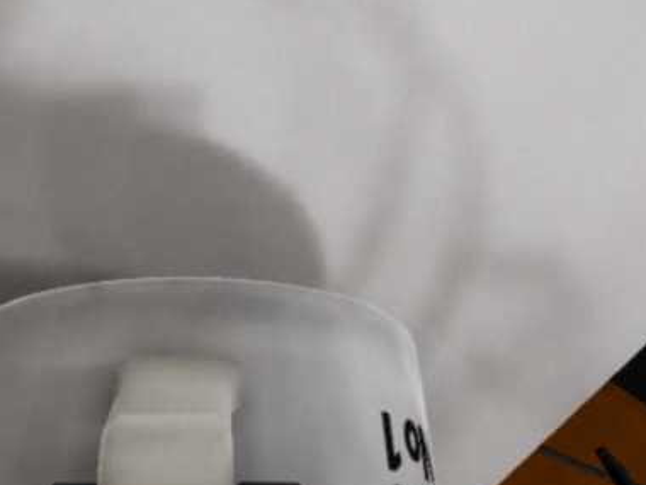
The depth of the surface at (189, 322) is 7.0in.
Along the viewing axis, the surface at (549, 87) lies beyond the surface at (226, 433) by 4.3in.
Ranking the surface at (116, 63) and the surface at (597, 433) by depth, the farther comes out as the surface at (597, 433).
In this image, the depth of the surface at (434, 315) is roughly 10.6in.
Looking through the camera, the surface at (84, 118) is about 9.2in away.
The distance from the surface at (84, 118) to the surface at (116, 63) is 0.5in.
